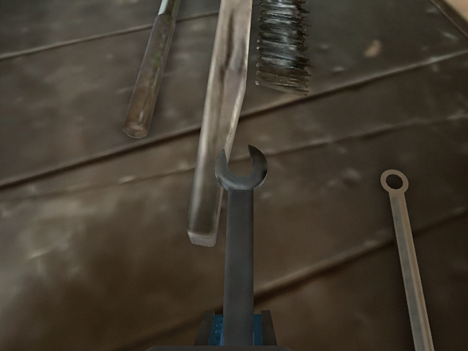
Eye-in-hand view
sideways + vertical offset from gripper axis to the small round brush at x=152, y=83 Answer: 6.1 centimeters to the left / 11.0 centimeters up.
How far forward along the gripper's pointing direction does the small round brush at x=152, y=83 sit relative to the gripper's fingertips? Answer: 10.4 centimeters.
